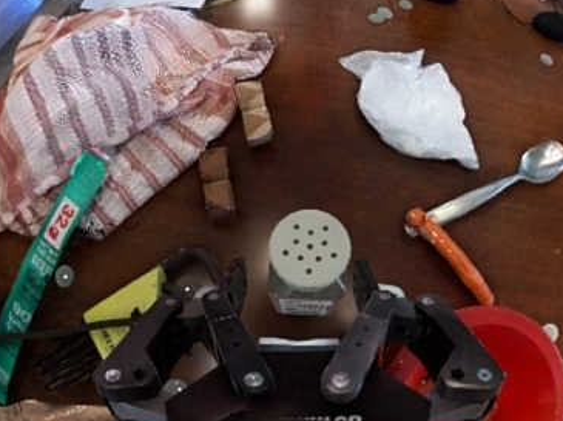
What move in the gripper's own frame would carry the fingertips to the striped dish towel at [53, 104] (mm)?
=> left: 221; up: 102; forward: 82
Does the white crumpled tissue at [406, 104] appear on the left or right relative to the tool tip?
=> right
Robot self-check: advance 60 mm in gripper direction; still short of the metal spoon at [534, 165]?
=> Yes.
